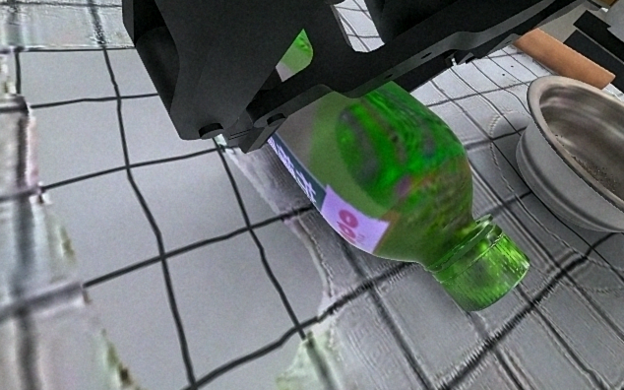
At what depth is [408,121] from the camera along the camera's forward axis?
9.0cm

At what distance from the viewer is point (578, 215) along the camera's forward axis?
0.507 feet

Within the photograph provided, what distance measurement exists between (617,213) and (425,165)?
139mm

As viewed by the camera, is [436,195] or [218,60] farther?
[436,195]

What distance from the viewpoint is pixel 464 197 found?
91mm

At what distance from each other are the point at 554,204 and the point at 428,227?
0.452ft

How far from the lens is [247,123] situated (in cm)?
8.6

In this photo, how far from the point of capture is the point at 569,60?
0.899ft

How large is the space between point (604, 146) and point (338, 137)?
0.24m

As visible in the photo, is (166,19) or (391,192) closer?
(166,19)

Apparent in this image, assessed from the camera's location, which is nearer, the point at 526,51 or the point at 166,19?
the point at 166,19

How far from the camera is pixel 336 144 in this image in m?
0.09

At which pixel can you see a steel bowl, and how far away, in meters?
(607, 128), 0.190 meters

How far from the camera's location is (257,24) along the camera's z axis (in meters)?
0.03

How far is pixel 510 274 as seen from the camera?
8.5 cm

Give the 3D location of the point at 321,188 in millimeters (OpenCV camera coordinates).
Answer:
(4, -3, 102)

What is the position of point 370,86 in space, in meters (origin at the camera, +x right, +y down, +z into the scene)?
(0.014, -0.026, 0.062)
